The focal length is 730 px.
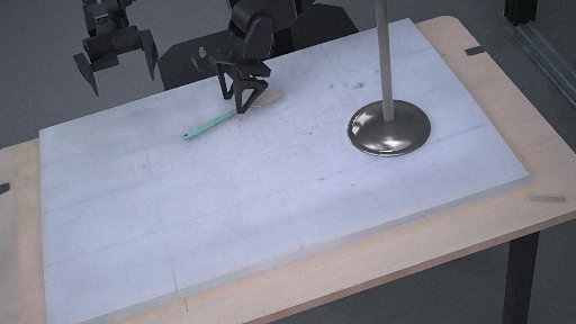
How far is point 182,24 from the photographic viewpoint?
2.831 m

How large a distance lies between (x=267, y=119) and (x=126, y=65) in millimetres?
1436

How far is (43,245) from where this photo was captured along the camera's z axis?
1245 mm

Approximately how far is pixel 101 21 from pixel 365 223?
569mm

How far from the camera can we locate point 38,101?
8.587 ft

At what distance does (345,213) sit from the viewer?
1198 mm

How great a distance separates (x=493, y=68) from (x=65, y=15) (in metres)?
2.106

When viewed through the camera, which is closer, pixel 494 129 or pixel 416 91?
pixel 494 129

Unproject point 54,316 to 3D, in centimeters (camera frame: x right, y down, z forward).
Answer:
(-36.1, 23.9, 113.4)

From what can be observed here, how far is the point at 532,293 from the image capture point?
1.747 m

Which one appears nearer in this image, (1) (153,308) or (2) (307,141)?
(1) (153,308)

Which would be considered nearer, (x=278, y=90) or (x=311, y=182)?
(x=311, y=182)

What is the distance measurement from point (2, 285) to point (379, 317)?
0.899 metres

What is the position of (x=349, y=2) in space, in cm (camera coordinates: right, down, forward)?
(23.0, -59.7, 275.0)

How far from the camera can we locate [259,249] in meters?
1.169

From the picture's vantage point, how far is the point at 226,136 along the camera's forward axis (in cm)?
137.7

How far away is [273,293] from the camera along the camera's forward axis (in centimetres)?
112.6
